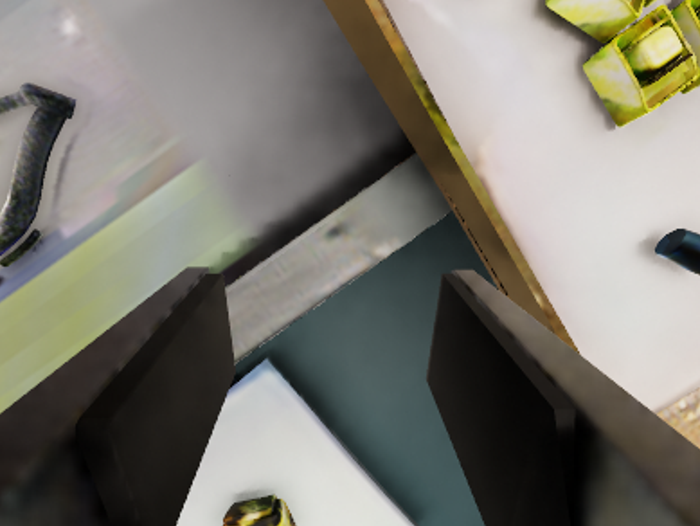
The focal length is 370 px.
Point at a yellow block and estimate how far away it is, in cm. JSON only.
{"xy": [659, 58], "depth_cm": 10.7}
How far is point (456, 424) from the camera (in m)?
0.06
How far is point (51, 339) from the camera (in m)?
0.25
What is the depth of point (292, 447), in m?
0.18
